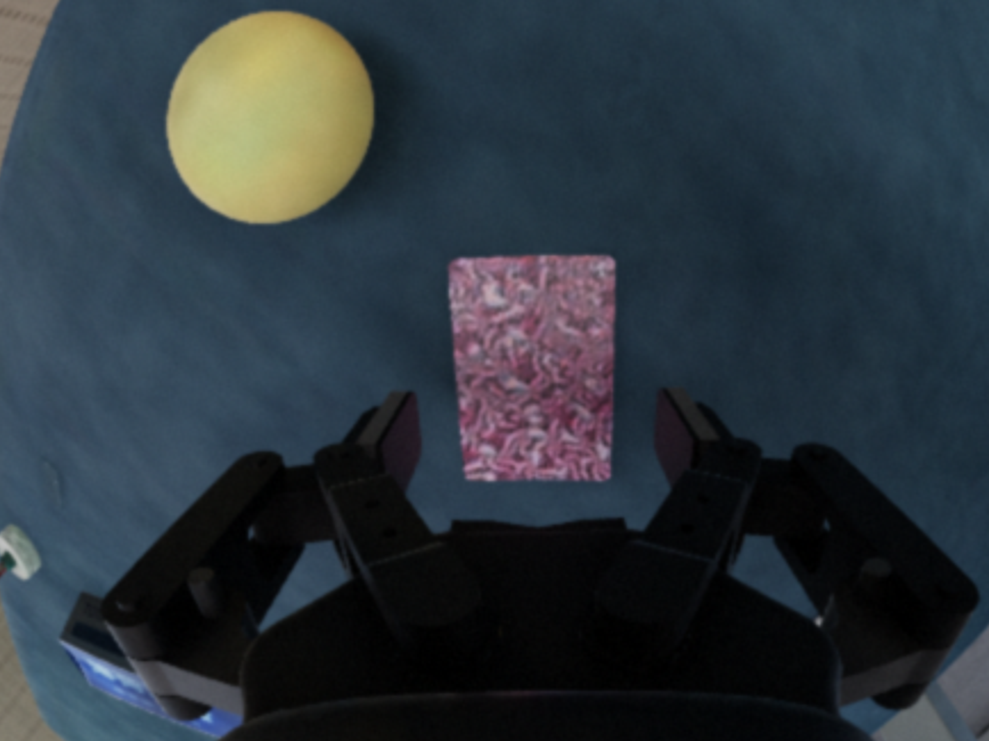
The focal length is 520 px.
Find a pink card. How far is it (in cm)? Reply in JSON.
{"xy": [502, 311], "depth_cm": 17.6}
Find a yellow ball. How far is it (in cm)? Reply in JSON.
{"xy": [281, 147], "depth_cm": 10.9}
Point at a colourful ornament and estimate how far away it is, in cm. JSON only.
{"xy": [19, 559], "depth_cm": 19.5}
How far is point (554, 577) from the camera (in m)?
0.072
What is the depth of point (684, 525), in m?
0.075
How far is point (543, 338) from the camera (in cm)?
17.9
